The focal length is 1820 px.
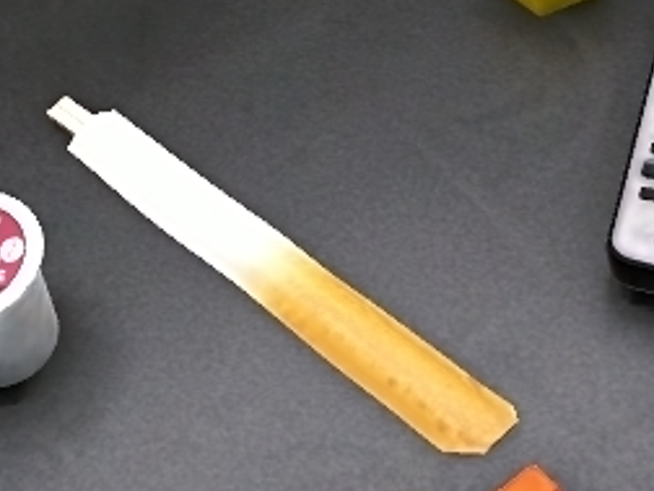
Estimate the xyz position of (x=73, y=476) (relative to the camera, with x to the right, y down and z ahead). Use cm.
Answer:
(-7.6, 6.9, 54.3)

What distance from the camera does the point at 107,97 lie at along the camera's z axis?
63.3cm

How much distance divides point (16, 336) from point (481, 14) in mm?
199

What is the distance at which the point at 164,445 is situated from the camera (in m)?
0.545

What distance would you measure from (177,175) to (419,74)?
8.9cm

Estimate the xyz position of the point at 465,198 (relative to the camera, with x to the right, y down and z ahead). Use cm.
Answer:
(4.4, -1.5, 58.3)

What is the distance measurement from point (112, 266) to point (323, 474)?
107mm

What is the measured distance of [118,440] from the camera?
548 mm

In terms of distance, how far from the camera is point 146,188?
599 millimetres

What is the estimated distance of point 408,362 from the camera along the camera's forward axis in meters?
0.543

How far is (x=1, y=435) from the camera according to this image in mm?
556

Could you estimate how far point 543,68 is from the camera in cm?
61.1

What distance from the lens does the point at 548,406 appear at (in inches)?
21.04

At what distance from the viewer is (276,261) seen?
0.573 m

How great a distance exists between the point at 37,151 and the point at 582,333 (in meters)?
0.199

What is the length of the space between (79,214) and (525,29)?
0.163m

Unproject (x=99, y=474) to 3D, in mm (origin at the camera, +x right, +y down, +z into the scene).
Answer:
(-68, 68, 542)

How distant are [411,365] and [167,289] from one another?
87 millimetres
